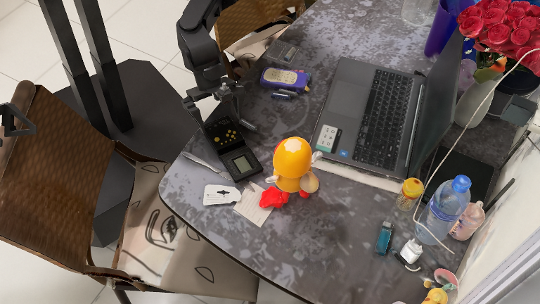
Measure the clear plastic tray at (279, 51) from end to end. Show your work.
Real size: about 9.9 cm
Endpoints: (268, 47), (300, 59)
Size in pixels = sqrt((300 - 268)^2 + (59 - 47)^2) = 34 px
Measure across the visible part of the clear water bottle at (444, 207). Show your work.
Real size: about 6.4 cm
Endpoints: (431, 198), (459, 218)
Size in pixels = sqrt((459 - 431)^2 + (218 - 198)^2) = 34 px
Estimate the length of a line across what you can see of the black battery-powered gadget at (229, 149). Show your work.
Real size: about 7.7 cm
Endpoints: (218, 158), (244, 140)
Size in pixels = sqrt((244 - 218)^2 + (158 - 140)^2) = 32 px
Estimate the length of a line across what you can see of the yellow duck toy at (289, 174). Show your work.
Real size: about 9.8 cm
Endpoints: (273, 170), (318, 182)
Size in pixels = sqrt((318 - 273)^2 + (182 - 170)^2) = 47 px
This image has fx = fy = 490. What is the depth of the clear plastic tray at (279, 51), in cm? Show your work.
Depth = focal length * real size / size in pixels = 490 * 9.9 / 34 = 142.7 cm
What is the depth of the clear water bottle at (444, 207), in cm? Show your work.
Depth = focal length * real size / size in pixels = 490 * 6.4 / 34 = 92.2 cm
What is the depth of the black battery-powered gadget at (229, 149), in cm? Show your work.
Depth = focal length * real size / size in pixels = 490 * 7.7 / 32 = 117.9 cm
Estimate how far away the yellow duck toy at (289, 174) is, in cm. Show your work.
Depth = focal length * real size / size in pixels = 490 * 9.8 / 47 = 102.2 cm
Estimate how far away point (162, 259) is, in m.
1.26
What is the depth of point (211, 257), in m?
1.27
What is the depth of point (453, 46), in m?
1.14
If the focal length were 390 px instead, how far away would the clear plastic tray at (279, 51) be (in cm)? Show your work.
Depth = focal length * real size / size in pixels = 390 * 9.9 / 34 = 113.6 cm
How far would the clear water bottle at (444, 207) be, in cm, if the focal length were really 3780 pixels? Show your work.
Depth = focal length * real size / size in pixels = 3780 * 6.4 / 34 = 711.5 cm
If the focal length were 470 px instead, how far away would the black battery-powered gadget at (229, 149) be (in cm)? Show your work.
Depth = focal length * real size / size in pixels = 470 * 7.7 / 32 = 113.1 cm
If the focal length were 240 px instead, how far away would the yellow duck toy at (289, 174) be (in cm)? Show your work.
Depth = focal length * real size / size in pixels = 240 * 9.8 / 47 = 50.0 cm
